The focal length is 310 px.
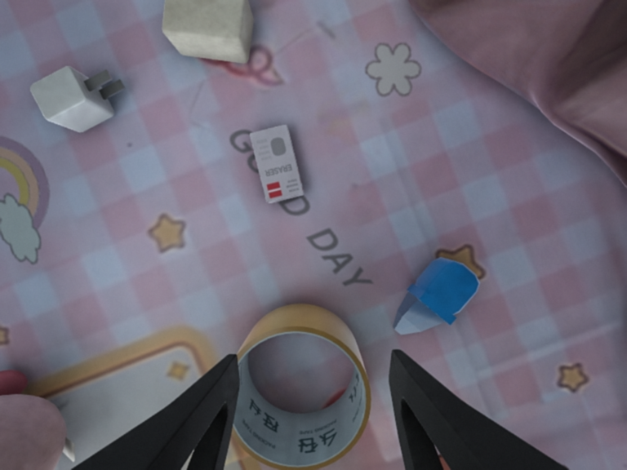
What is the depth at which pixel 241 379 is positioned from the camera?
197mm

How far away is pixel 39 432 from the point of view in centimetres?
18.2

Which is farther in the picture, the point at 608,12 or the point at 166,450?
the point at 608,12

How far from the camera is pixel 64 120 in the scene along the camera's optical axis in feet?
0.62

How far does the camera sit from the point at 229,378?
0.314 feet

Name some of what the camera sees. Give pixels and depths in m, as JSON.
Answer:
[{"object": "small white block", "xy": [273, 144], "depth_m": 0.198}, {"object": "white charger", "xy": [79, 111], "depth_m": 0.189}, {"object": "yellow tape roll", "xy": [303, 445], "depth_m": 0.185}]

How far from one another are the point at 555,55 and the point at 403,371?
0.19 m

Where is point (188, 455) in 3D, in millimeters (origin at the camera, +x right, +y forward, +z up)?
(-28, 68, -49)

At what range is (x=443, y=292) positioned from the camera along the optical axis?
185mm

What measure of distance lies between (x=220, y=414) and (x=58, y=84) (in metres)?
0.21

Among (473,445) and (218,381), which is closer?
(473,445)

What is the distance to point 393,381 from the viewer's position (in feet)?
0.33

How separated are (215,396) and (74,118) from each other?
0.20m

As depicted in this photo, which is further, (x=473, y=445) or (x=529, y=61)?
(x=529, y=61)

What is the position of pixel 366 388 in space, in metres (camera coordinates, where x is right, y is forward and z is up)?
(0.029, 0.168, -0.084)

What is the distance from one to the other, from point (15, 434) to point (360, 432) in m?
0.19

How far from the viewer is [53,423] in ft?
0.63

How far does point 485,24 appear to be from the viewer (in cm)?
18.0
